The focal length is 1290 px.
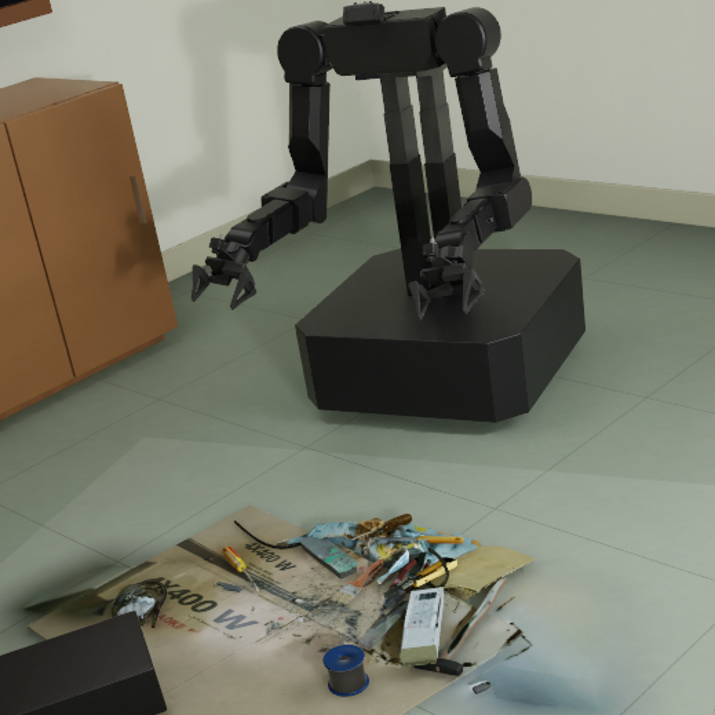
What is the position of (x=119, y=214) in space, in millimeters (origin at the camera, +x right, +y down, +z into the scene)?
(-693, -414, 3770)

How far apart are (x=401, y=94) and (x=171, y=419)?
3.473 ft

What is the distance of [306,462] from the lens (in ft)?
10.36

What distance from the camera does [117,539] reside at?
294.8 cm

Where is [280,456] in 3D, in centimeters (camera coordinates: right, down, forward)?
(-19.3, 24.8, 320.4)

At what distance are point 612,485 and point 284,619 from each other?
802 millimetres

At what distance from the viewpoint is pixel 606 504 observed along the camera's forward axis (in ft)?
9.10

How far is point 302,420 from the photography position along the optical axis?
11.058 feet

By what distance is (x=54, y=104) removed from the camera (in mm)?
3577

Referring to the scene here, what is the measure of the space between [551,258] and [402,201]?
18.32 inches

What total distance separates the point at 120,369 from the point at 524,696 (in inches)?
78.77

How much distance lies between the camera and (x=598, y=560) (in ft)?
8.49

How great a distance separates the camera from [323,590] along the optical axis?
2.62 meters

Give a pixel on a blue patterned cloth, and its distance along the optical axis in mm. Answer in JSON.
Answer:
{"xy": [335, 533], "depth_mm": 2747}

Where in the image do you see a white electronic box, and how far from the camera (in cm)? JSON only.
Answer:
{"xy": [427, 608], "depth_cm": 242.8}

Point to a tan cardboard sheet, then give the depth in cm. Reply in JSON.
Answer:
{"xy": [477, 561], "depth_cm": 260.9}

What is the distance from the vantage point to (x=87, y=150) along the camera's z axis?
3656 mm
